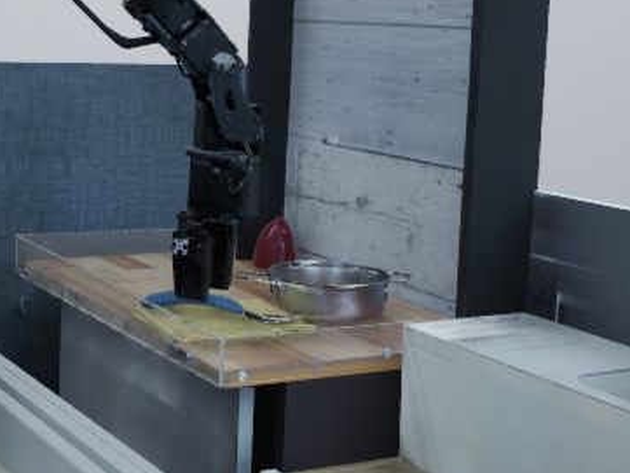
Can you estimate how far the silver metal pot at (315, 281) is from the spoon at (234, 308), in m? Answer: approx 0.139 meters
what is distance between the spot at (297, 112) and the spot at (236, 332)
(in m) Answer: It comes to 0.348 meters.
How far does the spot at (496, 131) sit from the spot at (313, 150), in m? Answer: Estimated: 0.290 meters.
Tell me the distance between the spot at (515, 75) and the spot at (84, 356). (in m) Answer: Around 0.435 meters, point to point.
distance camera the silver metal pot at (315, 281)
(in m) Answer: The depth is 1.103 meters.
